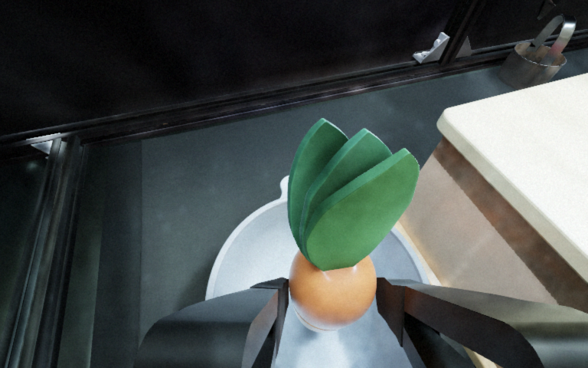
- Calculate the distance from the metal kitchenware at (x=526, y=71) to the toy carrot at (x=365, y=188). (in millimeters)
- 393 mm
- In this picture, how far from the camera is the metal kitchenware at (x=526, y=71)? (in millimeters)
- 315 mm
- Estimate the real-world distance between pixel (x=570, y=16) and pixel (x=473, y=222). (in millimeters)
- 327 mm
- What's the camera's distance to pixel (x=570, y=16)? (in millimeters)
- 286 mm
- Compare the depth of pixel (x=322, y=243) and pixel (x=387, y=244); which is closer to the camera?
- pixel (x=322, y=243)
- How much extra depth does pixel (x=161, y=297) have over pixel (x=473, y=222)? (in millimeters)
- 39 mm
